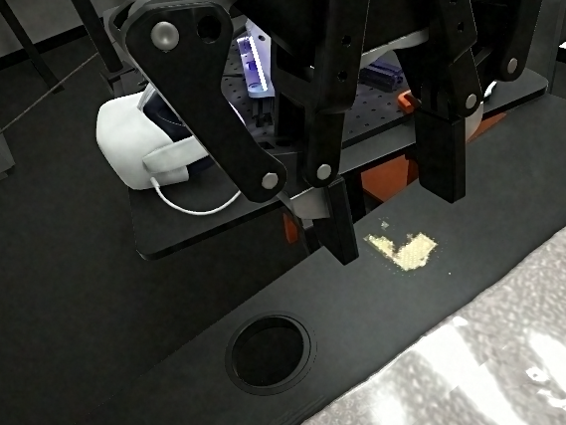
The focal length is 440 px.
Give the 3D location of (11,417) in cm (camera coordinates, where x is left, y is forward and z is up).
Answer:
(75.4, 127.9, -57.1)

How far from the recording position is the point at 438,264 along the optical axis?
1.455ft

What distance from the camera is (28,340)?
4.788 ft

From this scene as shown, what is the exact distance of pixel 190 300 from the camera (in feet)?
4.689

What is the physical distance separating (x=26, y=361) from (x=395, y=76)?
138.8 centimetres

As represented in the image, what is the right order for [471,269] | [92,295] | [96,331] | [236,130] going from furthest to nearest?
[92,295]
[96,331]
[471,269]
[236,130]

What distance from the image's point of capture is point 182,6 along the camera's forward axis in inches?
3.81

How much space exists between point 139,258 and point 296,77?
5.205 ft

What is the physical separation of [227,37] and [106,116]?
0.552 meters

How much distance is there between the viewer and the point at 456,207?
19.34 inches

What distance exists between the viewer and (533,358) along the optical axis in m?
0.352

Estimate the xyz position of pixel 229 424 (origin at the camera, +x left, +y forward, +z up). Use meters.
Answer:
(0.045, 0.379, -0.181)

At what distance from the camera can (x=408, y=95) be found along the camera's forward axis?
592mm

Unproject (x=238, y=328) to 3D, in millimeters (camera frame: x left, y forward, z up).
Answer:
(44, 443, -116)

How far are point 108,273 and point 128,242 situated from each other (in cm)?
14.3

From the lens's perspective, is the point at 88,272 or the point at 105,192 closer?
the point at 88,272

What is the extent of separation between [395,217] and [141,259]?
128.6 cm

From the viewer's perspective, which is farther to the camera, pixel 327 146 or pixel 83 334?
pixel 83 334

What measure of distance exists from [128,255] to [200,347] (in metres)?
1.291

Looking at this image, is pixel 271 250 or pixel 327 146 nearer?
pixel 327 146

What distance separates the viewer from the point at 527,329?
369 millimetres

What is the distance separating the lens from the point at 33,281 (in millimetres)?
1650

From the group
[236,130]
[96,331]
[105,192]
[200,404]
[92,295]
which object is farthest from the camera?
[105,192]
